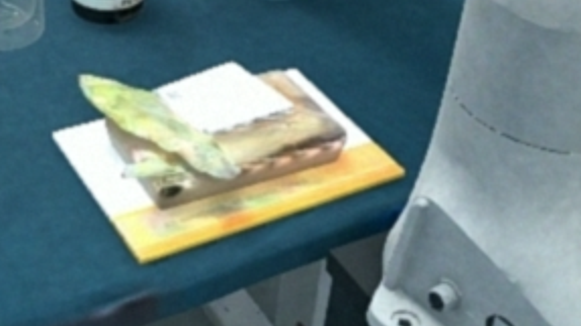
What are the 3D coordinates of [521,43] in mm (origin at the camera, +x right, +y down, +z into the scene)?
(110, -58, 507)

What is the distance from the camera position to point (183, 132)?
68.7 cm

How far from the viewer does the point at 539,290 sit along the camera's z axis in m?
0.544

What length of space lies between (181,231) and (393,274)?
14.0cm

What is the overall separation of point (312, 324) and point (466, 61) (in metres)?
0.854

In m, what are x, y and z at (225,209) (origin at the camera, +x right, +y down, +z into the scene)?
(-0.043, 0.031, 0.688)

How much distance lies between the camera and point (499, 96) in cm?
52.9

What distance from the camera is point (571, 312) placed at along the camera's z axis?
53.8cm

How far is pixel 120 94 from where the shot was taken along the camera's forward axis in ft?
2.311

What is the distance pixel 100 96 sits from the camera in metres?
0.699

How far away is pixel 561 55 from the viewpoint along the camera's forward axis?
499 millimetres

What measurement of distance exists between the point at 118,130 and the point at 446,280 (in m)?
0.249

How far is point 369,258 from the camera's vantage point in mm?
653

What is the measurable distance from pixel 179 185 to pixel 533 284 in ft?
0.770

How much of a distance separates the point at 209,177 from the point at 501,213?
0.673ft

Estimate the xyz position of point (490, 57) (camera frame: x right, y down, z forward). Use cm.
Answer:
(9.9, -5.3, 52.4)

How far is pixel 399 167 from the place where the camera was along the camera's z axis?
74.5cm
